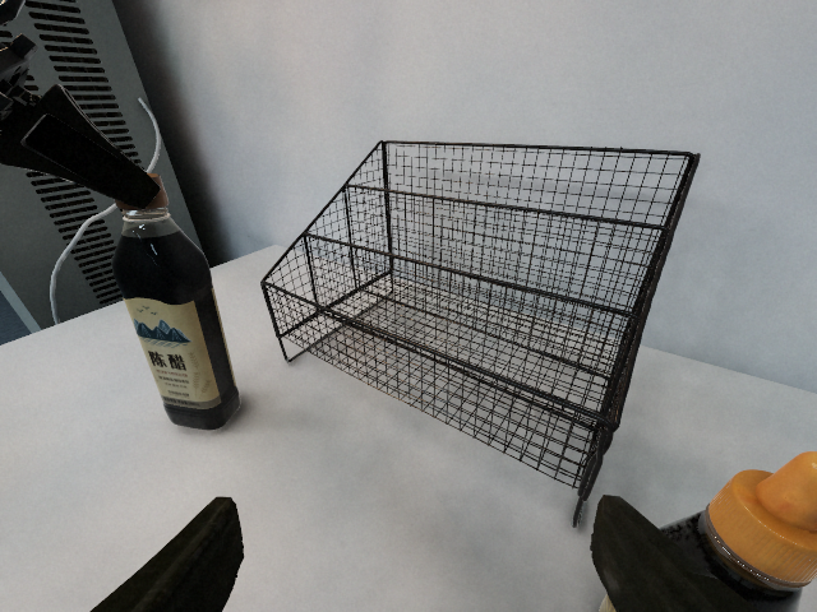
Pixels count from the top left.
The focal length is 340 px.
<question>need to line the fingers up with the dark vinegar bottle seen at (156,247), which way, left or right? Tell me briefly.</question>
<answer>left</answer>
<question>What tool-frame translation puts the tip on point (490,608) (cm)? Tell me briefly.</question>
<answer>Approximately 5.1 cm right, 16.6 cm down and 8.2 cm forward.</answer>
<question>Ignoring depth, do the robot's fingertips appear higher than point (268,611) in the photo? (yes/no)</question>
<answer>Yes.</answer>
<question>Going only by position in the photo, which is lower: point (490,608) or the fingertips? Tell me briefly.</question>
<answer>Point (490,608) is lower in the photo.</answer>
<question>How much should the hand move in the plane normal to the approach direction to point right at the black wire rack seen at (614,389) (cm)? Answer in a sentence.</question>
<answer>To center the black wire rack seen at (614,389) on the tool axis, the gripper moves 15.2 cm right and 4.7 cm down.</answer>
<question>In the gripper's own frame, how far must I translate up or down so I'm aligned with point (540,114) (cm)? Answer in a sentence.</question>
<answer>For the arm to point straight at point (540,114), its up/down shift in gripper coordinates is 18.8 cm up.</answer>
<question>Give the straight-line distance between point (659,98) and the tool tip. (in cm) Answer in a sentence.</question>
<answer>I estimate 43.1 cm.</answer>
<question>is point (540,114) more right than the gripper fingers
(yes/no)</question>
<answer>yes</answer>
